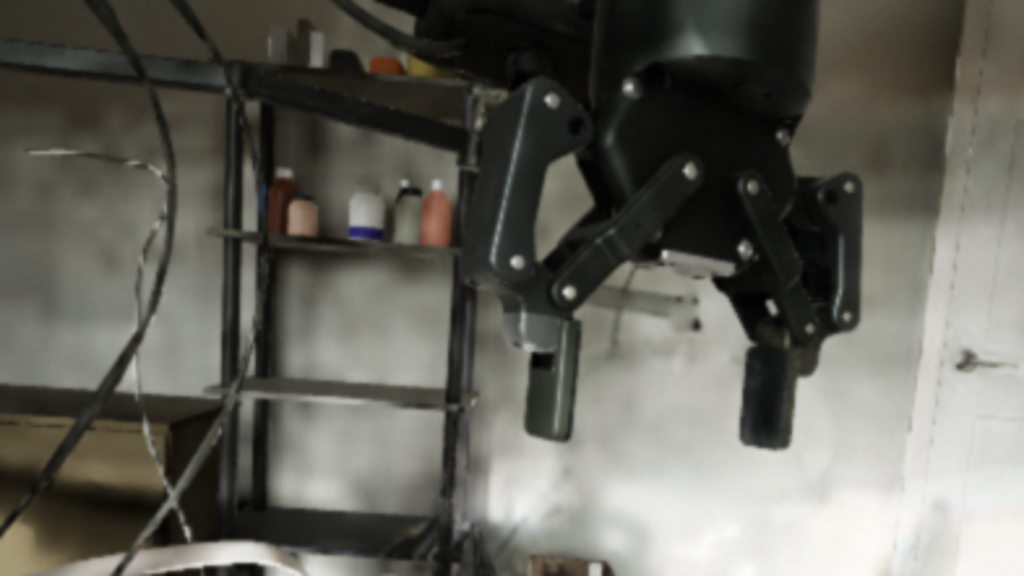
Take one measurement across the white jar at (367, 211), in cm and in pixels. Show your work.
True size: about 12.1 cm
Edges: (367, 185), (367, 239)
Size in the image = 239 - 185 = 54 px
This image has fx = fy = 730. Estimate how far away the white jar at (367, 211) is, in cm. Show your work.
Distance from the camera = focal length * true size / size in the image = 730 * 12.1 / 54 = 163.6 cm
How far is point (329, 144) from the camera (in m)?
1.91
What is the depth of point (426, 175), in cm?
192.3
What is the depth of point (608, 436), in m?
2.02
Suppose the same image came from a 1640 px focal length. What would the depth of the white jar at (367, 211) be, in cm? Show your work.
Distance from the camera = focal length * true size / size in the image = 1640 * 12.1 / 54 = 367.5 cm
